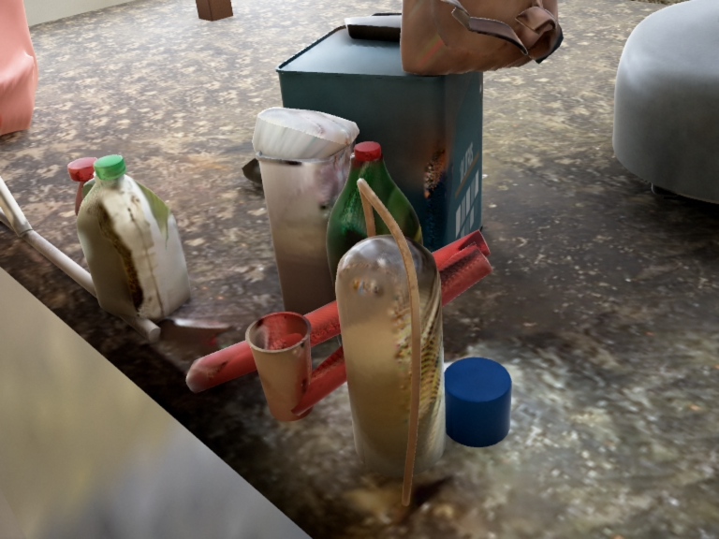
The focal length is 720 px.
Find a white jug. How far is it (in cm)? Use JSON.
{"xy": [128, 236], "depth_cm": 98.1}
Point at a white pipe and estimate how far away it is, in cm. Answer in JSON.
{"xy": [12, 205], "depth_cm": 132.4}
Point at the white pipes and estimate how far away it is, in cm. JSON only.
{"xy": [58, 258], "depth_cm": 123.5}
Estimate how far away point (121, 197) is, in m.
0.988
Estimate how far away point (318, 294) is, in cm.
99.7
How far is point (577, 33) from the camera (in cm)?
219.3
